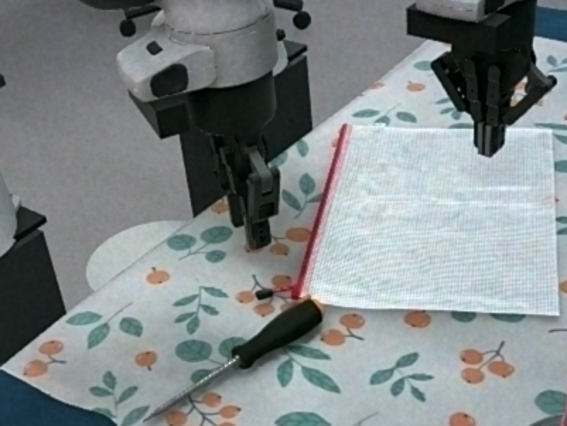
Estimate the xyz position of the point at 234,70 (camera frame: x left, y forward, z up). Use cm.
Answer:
(3.9, 79.5, 11.2)

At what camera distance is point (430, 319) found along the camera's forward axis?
3.037 ft

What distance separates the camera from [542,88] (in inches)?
36.88

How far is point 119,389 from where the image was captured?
2.888ft

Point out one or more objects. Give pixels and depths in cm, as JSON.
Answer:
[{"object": "black screwdriver", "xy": [262, 344], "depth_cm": 88.6}, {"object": "white pouch", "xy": [426, 194], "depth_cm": 108.9}]

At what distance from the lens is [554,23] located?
1.438m

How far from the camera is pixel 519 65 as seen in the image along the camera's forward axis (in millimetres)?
942

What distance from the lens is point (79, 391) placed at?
884 mm

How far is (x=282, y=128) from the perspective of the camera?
1.430 m

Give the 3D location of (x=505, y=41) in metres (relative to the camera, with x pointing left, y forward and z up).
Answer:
(-0.192, 0.881, 0.147)

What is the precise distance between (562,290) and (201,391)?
0.353 m

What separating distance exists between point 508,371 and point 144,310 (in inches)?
13.92

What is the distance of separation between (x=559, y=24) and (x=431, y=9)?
0.616m

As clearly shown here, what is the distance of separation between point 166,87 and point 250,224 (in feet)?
0.541

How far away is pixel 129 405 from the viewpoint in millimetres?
862
